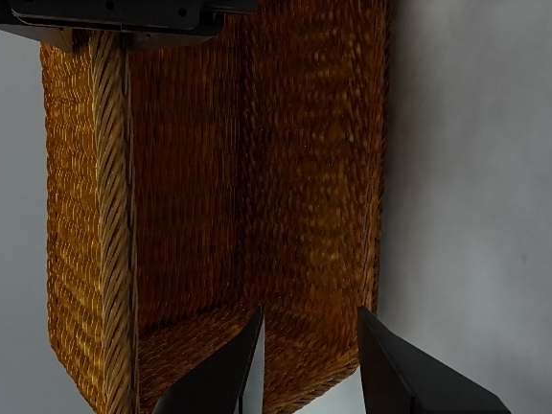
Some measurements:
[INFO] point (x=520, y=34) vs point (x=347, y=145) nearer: Point (x=520, y=34).
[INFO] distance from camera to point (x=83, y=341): 253 mm.
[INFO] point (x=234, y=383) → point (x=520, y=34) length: 182 mm.
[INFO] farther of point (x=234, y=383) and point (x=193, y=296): Point (x=193, y=296).
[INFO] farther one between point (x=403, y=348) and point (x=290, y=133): Point (x=290, y=133).
